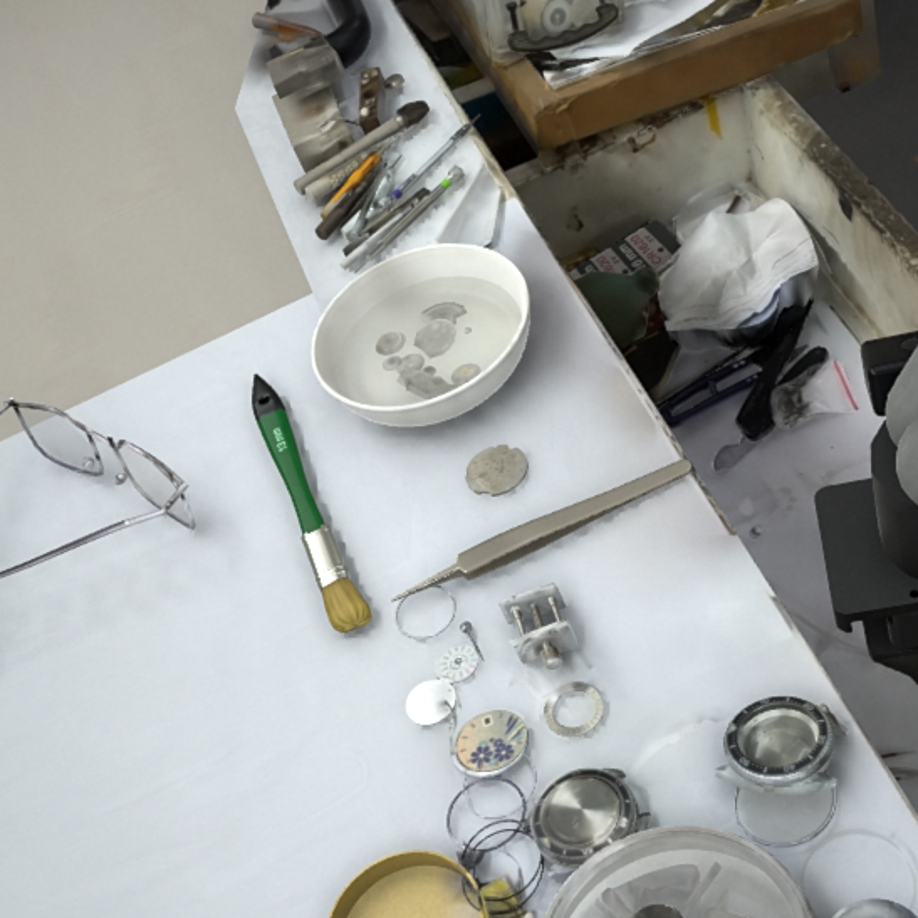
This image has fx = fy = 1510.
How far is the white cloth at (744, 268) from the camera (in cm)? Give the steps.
Physical size ~ 10.3 cm
Edge pixels: (669, 332), (801, 221)
Apparent size = sqrt((801 - 669)**2 + (332 - 221)**2) = 172 px
Distance = focal length * physical size / apparent size = 1510 * 10.3 / 172 = 90.4 cm
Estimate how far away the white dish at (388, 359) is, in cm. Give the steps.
Physical size ~ 10.4 cm
Edge pixels: (322, 387), (526, 285)
Apparent size = sqrt((526 - 322)**2 + (387 - 285)**2) = 228 px
Distance = focal length * physical size / apparent size = 1510 * 10.4 / 228 = 68.9 cm
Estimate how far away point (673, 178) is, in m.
0.946
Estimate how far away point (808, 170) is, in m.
0.872
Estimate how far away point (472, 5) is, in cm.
91.4
